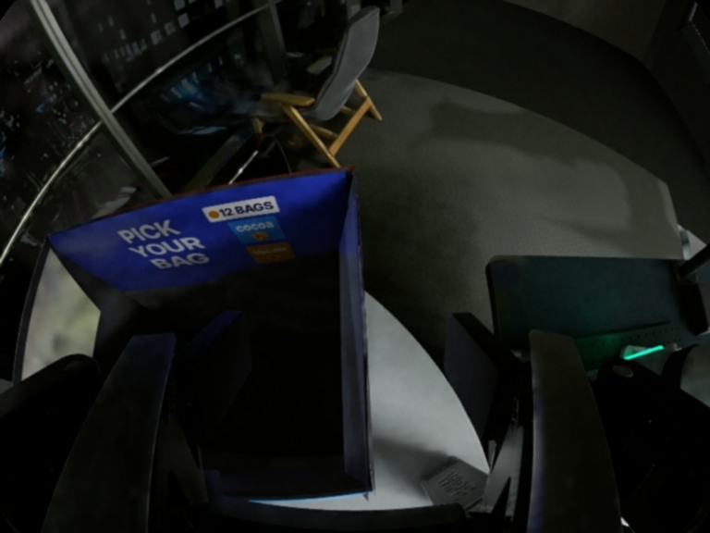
[request] Tell me how far it is between the spot at (669, 346) and the armchair at (353, 47). Answer in a sentence.
[reply] The 3D distance between the spot at (669, 346) and the armchair at (353, 47) comes to 157.7 cm.
[request] Tell me how far it is between the spot at (110, 119) and the spot at (355, 472). Answer in a sentence.
[reply] The 3D distance between the spot at (110, 119) and the spot at (355, 472) comes to 179.7 cm.
[request] Tell me how far it is between the spot at (172, 288) and the spot at (322, 357). Answer in a sentence.
[reply] The 3D distance between the spot at (172, 288) and the spot at (322, 357) comes to 17.4 cm.
[request] Tell me how far it is between the spot at (417, 253) and the spot at (409, 228). Answer in a sentence.
[reply] The 3D distance between the spot at (417, 253) and the spot at (409, 228) comes to 16.5 cm.
[request] Work out how far the spot at (172, 288) is from the camera's viewpoint. Answer in a sentence.
[reply] The estimated depth of the spot at (172, 288) from the camera is 22.2 cm.
[request] Estimate depth: the spot at (110, 119). Answer in a sentence.
[reply] The z-distance from the camera to the spot at (110, 119) is 104.3 cm.
[request] What's the additional depth of the spot at (409, 228) compared with the spot at (669, 346)? Answer in a sentence.
[reply] Subtracting the depth of the spot at (669, 346) from that of the spot at (409, 228) gives 139.8 cm.
[request] Compute the depth of the armchair at (353, 47) in camera coordinates. Answer in a sentence.
[reply] The armchair at (353, 47) sits 117.8 cm from the camera.
